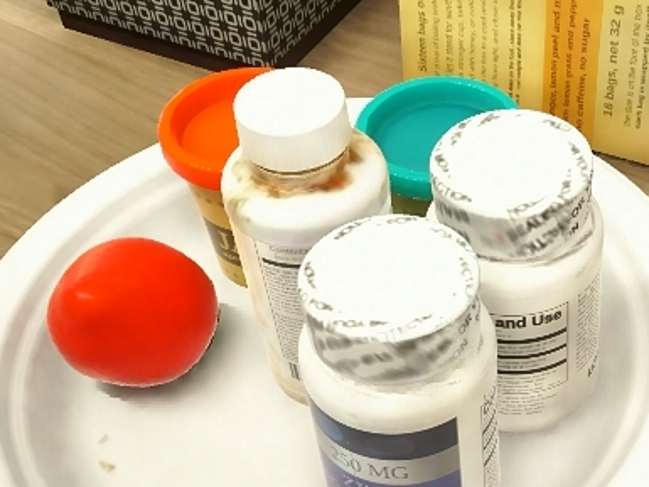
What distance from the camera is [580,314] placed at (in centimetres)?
26.5

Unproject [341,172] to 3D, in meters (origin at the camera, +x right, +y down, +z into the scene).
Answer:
(0.005, -0.017, 0.265)

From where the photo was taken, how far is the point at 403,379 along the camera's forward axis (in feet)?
0.733

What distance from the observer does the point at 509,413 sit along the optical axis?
0.286m

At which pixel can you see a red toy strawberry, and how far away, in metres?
(96, 305), 0.289 metres

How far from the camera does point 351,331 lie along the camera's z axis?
0.714 ft

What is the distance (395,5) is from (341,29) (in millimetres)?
28

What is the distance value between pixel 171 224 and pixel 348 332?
16.2 centimetres

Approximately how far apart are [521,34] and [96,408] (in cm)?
18.5

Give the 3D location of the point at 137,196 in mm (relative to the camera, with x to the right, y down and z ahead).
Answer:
(-60, -15, 364)

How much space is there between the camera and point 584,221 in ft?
0.824

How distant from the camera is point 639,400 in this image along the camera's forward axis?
0.914ft

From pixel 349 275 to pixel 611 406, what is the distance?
10.4 centimetres

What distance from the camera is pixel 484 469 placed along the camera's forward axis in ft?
0.834

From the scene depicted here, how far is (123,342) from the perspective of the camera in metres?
0.296
